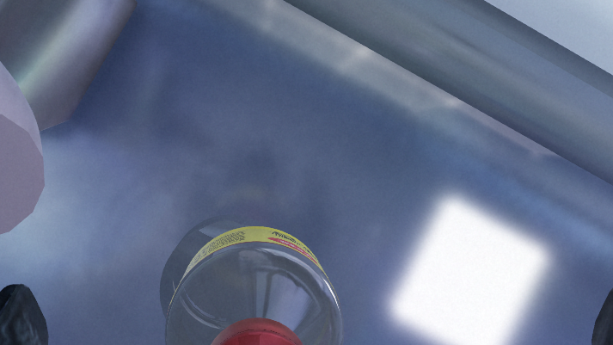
* **the spot at pixel 92,49 depth (from camera) (cm):** 32
* **the bottle at 225,276 camera distance (cm):** 22
* **Euclidean distance the bottle at 225,276 to the spot at pixel 607,87 (cm):** 13
* **est. distance the spot at pixel 75,31 to the spot at pixel 570,126 (cm):** 21
* **the spot at pixel 75,31 depth from viewpoint (cm):** 27
* **the spot at pixel 567,48 vs the spot at pixel 42,59 nearer:** spot at pixel 567,48
* **farther object (the spot at pixel 511,78 | the spot at pixel 607,87):** spot at pixel 511,78
* **distance from camera to the spot at pixel 570,126 (cm):** 32
